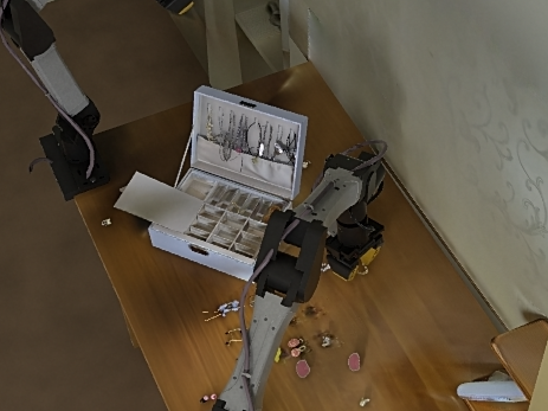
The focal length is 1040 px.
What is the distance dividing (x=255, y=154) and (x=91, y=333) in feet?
3.246

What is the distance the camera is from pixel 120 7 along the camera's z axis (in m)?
3.659

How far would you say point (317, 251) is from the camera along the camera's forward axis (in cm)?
160.1

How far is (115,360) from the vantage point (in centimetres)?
274.4

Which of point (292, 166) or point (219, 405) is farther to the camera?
point (292, 166)

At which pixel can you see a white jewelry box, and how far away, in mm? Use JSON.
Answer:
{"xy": [187, 212], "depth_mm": 2019}

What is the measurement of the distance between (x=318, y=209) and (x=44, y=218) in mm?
1601

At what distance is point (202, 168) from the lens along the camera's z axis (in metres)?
2.088

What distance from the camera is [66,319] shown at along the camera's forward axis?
111.62 inches

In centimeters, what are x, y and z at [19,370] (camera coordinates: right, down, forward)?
(-67.5, 43.6, 274.1)

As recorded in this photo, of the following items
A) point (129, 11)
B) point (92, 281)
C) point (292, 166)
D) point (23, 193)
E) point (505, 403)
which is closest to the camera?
point (505, 403)

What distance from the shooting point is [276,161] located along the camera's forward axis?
79.99 inches

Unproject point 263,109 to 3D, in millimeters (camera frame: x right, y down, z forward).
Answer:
(-20, -181, 1963)

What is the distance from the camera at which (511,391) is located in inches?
68.43

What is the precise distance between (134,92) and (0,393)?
1.127 m

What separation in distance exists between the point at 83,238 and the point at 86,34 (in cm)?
89.6

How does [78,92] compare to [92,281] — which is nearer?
[78,92]

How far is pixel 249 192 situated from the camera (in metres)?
2.052
